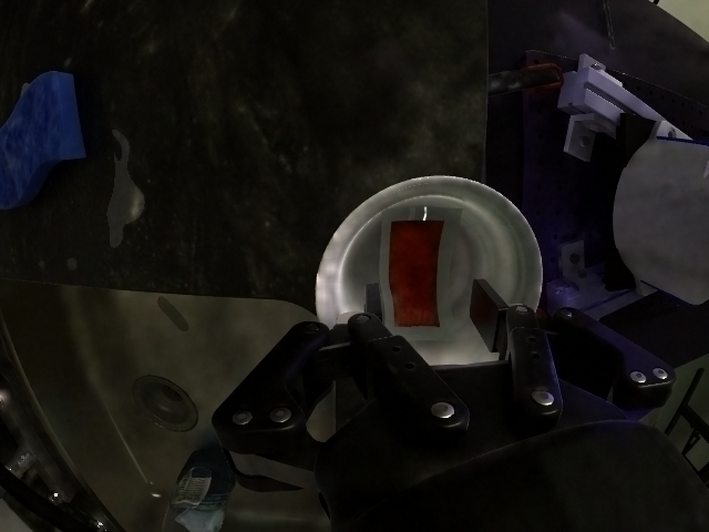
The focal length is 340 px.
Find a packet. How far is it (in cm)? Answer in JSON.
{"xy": [412, 306], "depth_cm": 20.4}
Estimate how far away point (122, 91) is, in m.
0.164
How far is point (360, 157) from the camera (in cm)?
18.5
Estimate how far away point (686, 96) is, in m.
0.259
